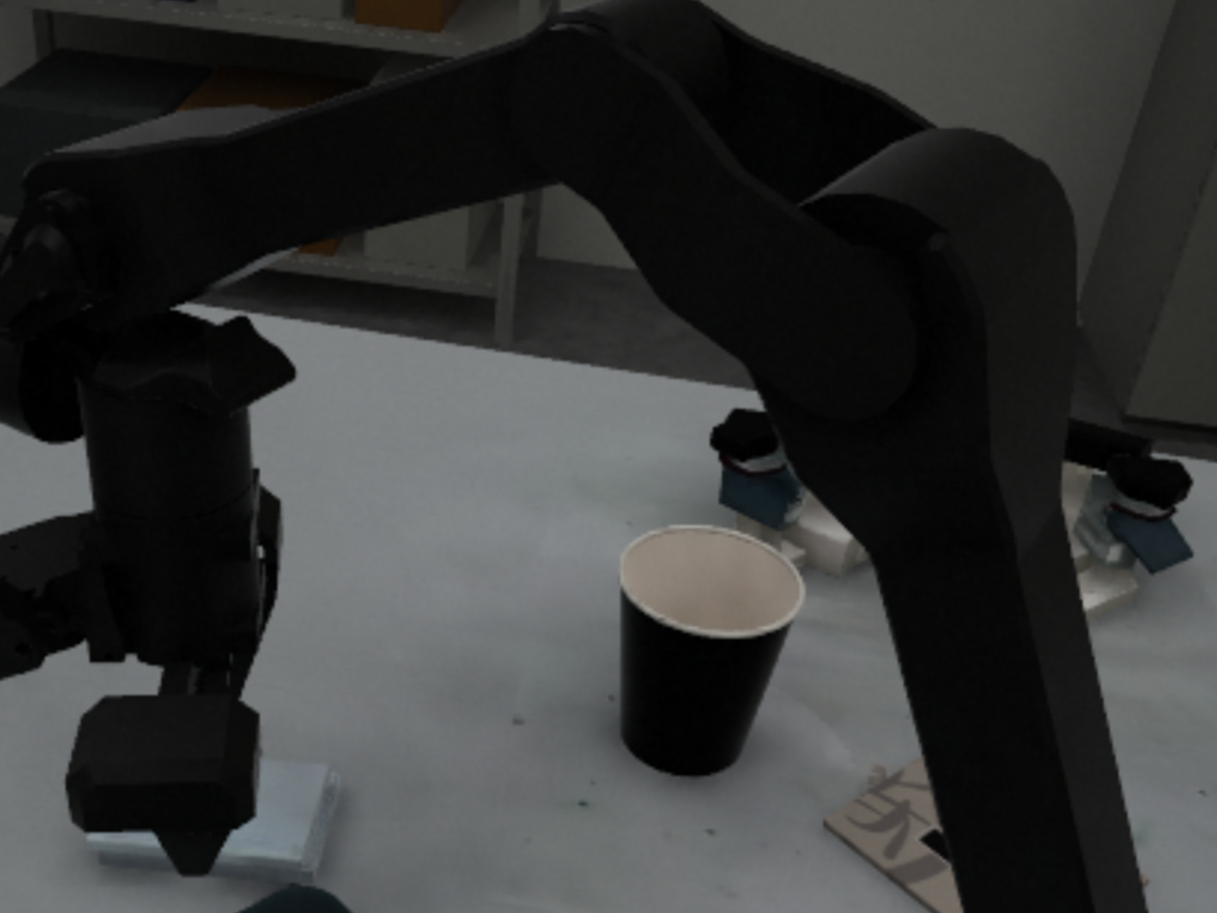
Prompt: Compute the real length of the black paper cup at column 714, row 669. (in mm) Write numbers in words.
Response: One hundred twenty-two millimetres.

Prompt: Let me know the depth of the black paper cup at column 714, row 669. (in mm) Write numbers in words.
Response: Six hundred seventy-one millimetres.

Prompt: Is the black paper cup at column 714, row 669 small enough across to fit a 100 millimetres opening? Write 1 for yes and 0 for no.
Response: 1

